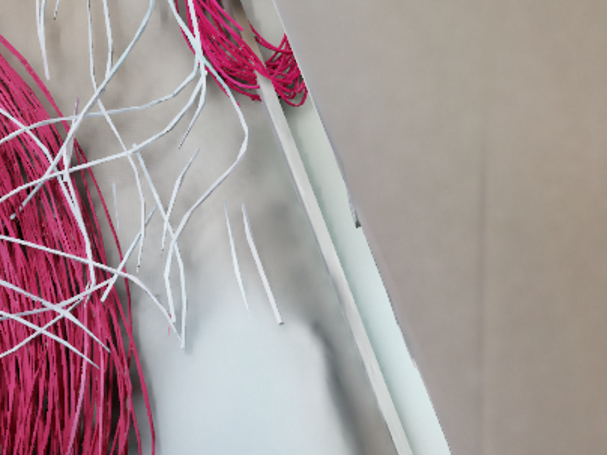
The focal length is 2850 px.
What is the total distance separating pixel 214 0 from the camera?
0.978 meters

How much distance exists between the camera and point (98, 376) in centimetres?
89.1

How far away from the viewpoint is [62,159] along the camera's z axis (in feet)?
3.099

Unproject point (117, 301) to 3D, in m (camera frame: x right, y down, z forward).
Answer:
(-0.059, 0.024, 0.913)

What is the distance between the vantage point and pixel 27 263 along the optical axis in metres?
0.915

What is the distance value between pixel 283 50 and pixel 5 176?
10.6 cm

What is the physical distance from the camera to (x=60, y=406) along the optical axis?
885 millimetres

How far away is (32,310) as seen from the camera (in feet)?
2.969

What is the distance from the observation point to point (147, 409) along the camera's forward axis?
35.03 inches

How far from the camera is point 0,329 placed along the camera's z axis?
2.956ft

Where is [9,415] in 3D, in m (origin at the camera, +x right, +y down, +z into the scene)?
(-0.091, 0.058, 0.881)

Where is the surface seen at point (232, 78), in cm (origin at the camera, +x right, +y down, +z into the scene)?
(-2.4, -5.0, 96.2)

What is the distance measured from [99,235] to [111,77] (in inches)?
2.41

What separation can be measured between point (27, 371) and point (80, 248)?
0.053m

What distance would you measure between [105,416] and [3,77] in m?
0.142

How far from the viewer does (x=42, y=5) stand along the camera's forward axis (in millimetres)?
982
